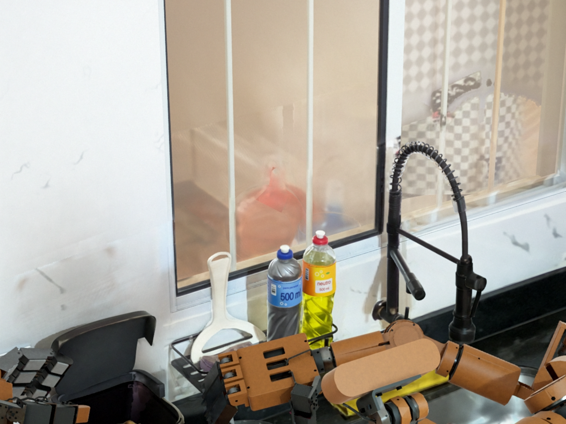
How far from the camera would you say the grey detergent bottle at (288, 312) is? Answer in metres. 2.56 m
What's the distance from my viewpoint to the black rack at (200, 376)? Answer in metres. 2.55 m
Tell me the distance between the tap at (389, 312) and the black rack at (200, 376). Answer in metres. 0.47 m
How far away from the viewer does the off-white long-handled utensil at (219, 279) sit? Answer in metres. 2.59 m
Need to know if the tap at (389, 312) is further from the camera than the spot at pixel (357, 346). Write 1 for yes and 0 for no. 1
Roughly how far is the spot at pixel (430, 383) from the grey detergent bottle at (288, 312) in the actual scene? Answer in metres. 0.45 m
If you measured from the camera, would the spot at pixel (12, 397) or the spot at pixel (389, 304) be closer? the spot at pixel (12, 397)
